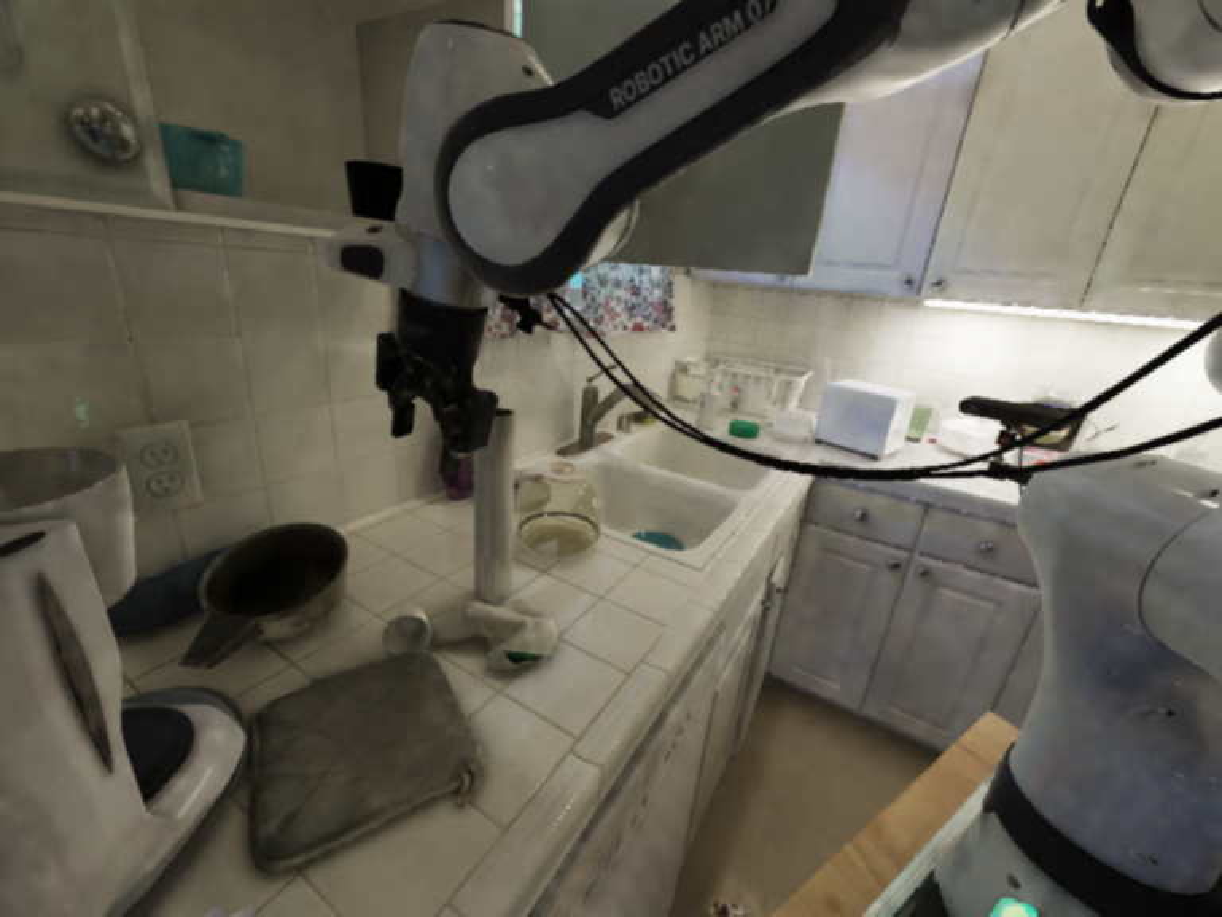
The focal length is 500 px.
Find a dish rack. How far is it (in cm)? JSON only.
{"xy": [697, 381], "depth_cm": 189.7}
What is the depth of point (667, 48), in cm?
22.9
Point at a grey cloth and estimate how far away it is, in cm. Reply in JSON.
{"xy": [322, 761], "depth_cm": 46.6}
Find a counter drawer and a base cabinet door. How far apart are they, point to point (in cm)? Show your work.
Counter drawer: pixel (904, 513), depth ≈ 142.4 cm
Base cabinet door: pixel (950, 655), depth ≈ 145.8 cm
Difference in the image plane ≈ 44.7 cm
Depth difference = 145.8 − 142.4 = 3.4 cm
Distance = √(difference in the image plane² + depth difference²) = √(44.7² + 3.4²) = 44.8 cm
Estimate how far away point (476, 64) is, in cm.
31.3
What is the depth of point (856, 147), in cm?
151.3
